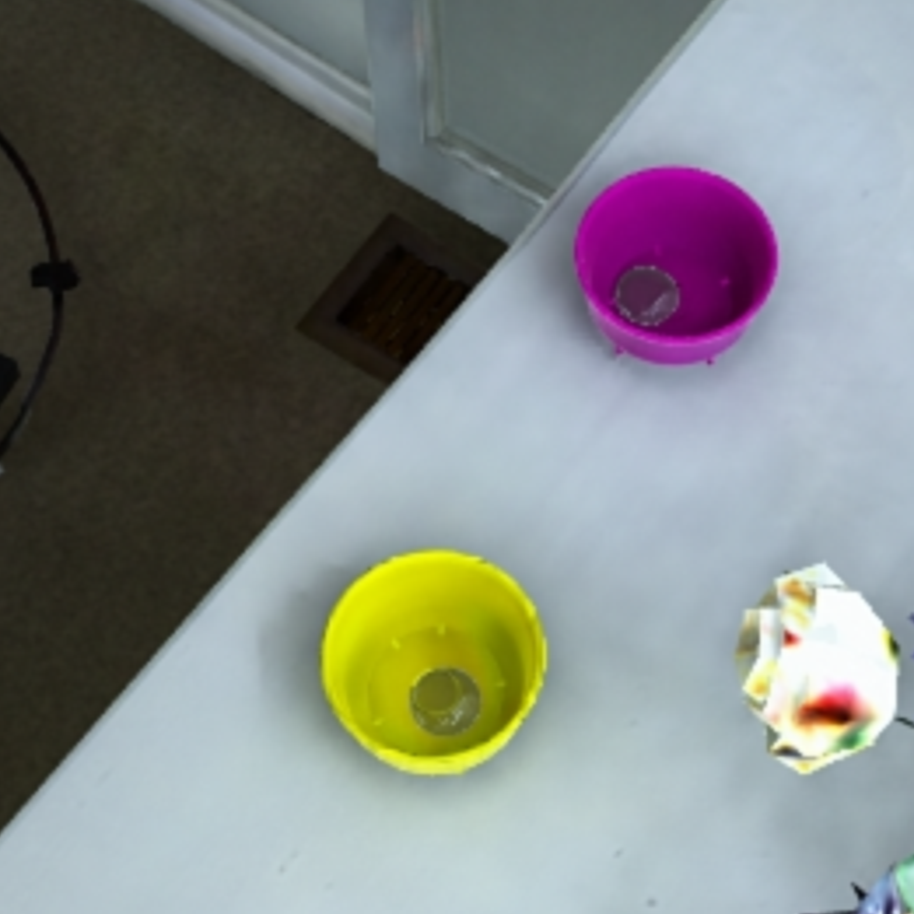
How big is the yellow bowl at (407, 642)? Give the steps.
Real size ≈ 6.0 cm
Opposite edges: (355, 581), (511, 736)
Apparent size = √((511 - 355)² + (736 - 581)²) = 220 px
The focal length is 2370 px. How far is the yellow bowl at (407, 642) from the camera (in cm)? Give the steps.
Distance = focal length · real size / apparent size = 2370 · 6.0 / 220 = 64.6 cm
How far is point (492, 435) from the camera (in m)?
0.70
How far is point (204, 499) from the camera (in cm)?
185.3
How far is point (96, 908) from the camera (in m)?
0.63
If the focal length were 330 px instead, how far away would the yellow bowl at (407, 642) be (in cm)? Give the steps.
Distance = focal length · real size / apparent size = 330 · 6.0 / 220 = 9.0 cm
